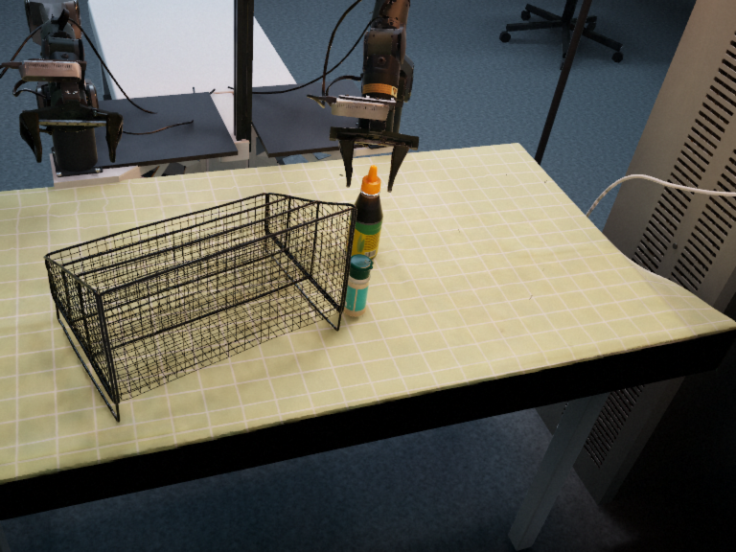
Checking: how far is the black wire rack at (95, 366) from my camera right now?
a) 199cm b) 100cm
-> b
Tell me how far into the scene the point at (646, 133) sits, measured from the camera.
a) 55cm b) 152cm c) 77cm d) 108cm
-> b
For this photo, is the point at (365, 343) or the point at (474, 535) closer to the camera?
a) the point at (365, 343) b) the point at (474, 535)
-> a
Guess how far the point at (576, 40) is from the lens.
a) 273cm b) 136cm c) 387cm d) 192cm
-> d
Checking: how far is the point at (320, 491) from my camera right now?
a) 181cm b) 322cm
-> a
Tell me how far into the scene the point at (318, 161) sits, measured from the camera.
a) 264cm b) 158cm c) 442cm
-> b
